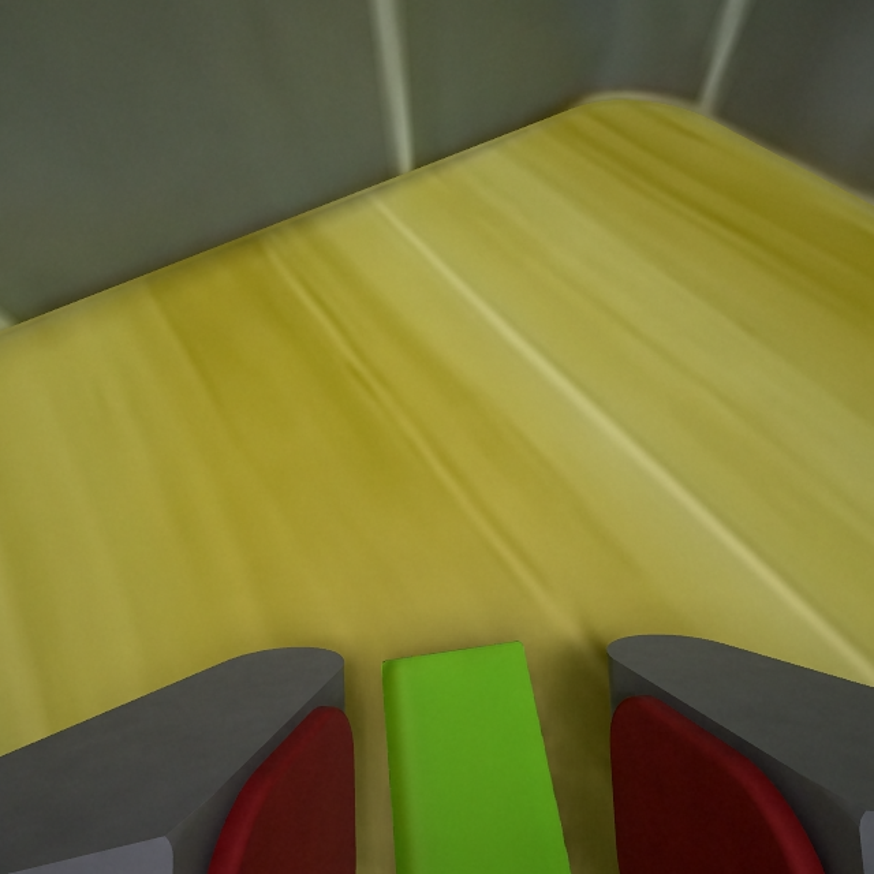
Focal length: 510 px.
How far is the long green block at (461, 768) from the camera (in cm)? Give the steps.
Actual size ≈ 2.8 cm
Endpoints: (389, 779), (547, 756)
Apparent size = √((547 - 389)² + (779 - 756)²) = 160 px
Depth = focal length × actual size / apparent size = 510 × 2.8 / 160 = 8.9 cm
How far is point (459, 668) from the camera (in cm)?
10.0
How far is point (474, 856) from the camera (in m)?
0.085
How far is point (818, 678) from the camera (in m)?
0.063
